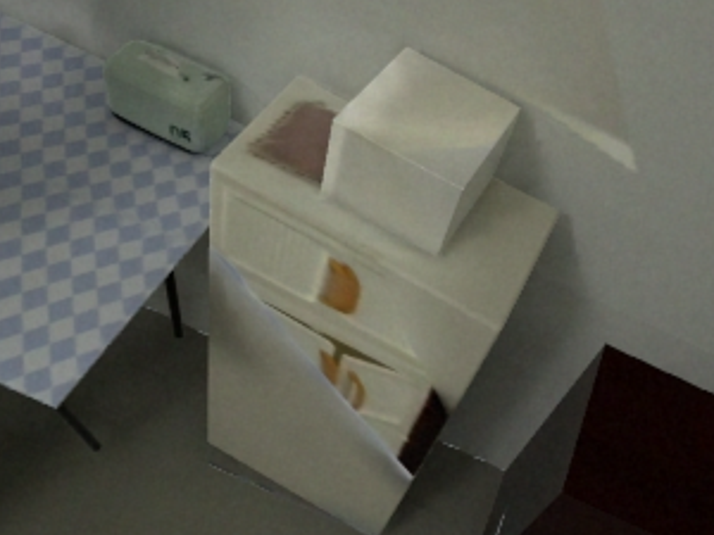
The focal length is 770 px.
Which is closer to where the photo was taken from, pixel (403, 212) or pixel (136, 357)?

pixel (403, 212)

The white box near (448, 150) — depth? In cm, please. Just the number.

103

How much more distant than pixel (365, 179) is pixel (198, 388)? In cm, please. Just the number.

83

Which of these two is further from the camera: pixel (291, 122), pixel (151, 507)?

pixel (151, 507)

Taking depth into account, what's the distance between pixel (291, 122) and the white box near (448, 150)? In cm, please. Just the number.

29

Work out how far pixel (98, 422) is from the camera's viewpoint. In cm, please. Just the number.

181

